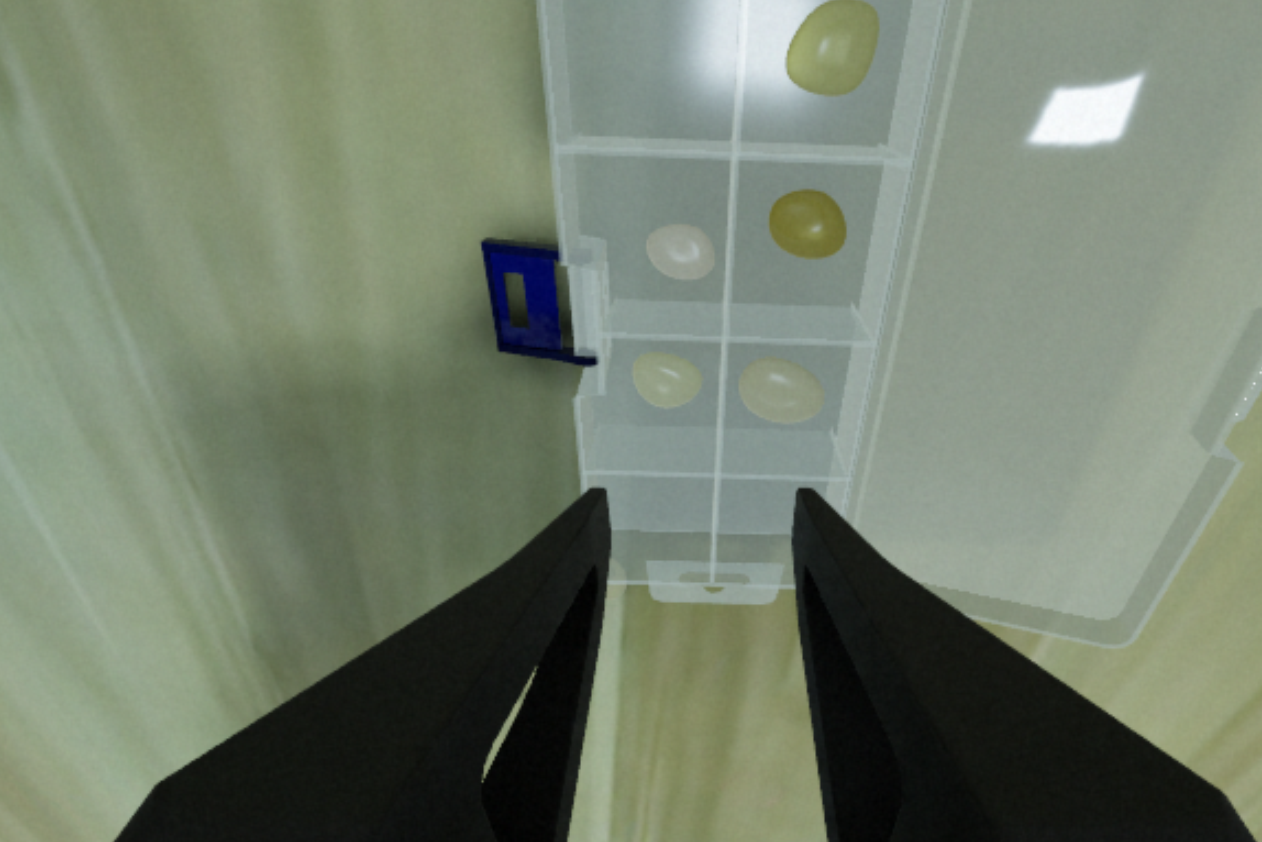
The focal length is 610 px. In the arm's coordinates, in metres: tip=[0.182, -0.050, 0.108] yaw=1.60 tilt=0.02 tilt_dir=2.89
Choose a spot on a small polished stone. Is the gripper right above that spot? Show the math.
Small polished stone: pixel (799, 225)
Where the gripper would land: (703, 411)
Gap right in the image ≈ 0.018 m
Gap up in the image ≈ 0.048 m
Image right, in the arm's axes = (cos(yaw), sin(yaw)) = (cos(1.60), sin(1.60)) = (-0.029, 1.000)
Image up, in the arm's axes = (-sin(yaw), cos(yaw)) = (-1.000, -0.029)
Move = gap right * image right + gap up * image up = 0.018 * (-0.029, 1.000) + 0.048 * (-1.000, -0.029) = (-0.049, 0.017) m
Target = tip + move = (0.182, -0.050) + (-0.049, 0.017) = (0.133, -0.033) m
Length of the move = sqrt((-0.049)^2 + 0.017^2) = 0.052 m
Lined up (within 0.02 m)? 0.052 >= 0.02, so no
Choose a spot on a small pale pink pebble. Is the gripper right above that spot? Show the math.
Small pale pink pebble: pixel (687, 245)
Where the gripper would land: (703, 411)
Gap right in the image ≈ -0.004 m
Gap up in the image ≈ 0.044 m
Image right, in the arm's axes = (cos(yaw), sin(yaw)) = (cos(1.60), sin(1.60)) = (-0.029, 1.000)
Image up, in the arm's axes = (-sin(yaw), cos(yaw)) = (-1.000, -0.029)
Move = gap right * image right + gap up * image up = -0.004 * (-0.029, 1.000) + 0.044 * (-1.000, -0.029) = (-0.044, -0.005) m
Target = tip + move = (0.182, -0.050) + (-0.044, -0.005) = (0.138, -0.055) m
Length of the move = sqrt((-0.044)^2 + (-0.005)^2) = 0.044 m
Lined up (within 0.02 m)? 0.044 >= 0.02, so no
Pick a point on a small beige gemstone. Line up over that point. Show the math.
Small beige gemstone: pixel (759, 385)
Where the gripper would land: (703, 411)
Gap right in the image ≈ 0.012 m
Gap up in the image ≈ 0.013 m
Image right, in the arm's axes = (cos(yaw), sin(yaw)) = (cos(1.60), sin(1.60)) = (-0.029, 1.000)
Image up, in the arm's axes = (-sin(yaw), cos(yaw)) = (-1.000, -0.029)
Move = gap right * image right + gap up * image up = 0.012 * (-0.029, 1.000) + 0.013 * (-1.000, -0.029) = (-0.013, 0.012) m
Target = tip + move = (0.182, -0.050) + (-0.013, 0.012) = (0.169, -0.038) m
Length of the move = sqrt((-0.013)^2 + 0.012^2) = 0.018 m
Lined up before moving (within 0.02 m)? 0.018 < 0.02, so yes
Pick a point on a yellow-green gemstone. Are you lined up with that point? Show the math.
Yellow-green gemstone: pixel (834, 31)
Where the gripper would land: (703, 411)
Gap right in the image ≈ 0.022 m
Gap up in the image ≈ 0.080 m
Image right, in the arm's axes = (cos(yaw), sin(yaw)) = (cos(1.60), sin(1.60)) = (-0.029, 1.000)
Image up, in the arm's axes = (-sin(yaw), cos(yaw)) = (-1.000, -0.029)
Move = gap right * image right + gap up * image up = 0.022 * (-0.029, 1.000) + 0.080 * (-1.000, -0.029) = (-0.081, 0.020) m
Target = tip + move = (0.182, -0.050) + (-0.081, 0.020) = (0.101, -0.030) m
Length of the move = sqrt((-0.081)^2 + 0.020^2) = 0.083 m
Lined up (within 0.02 m)? 0.083 >= 0.02, so no
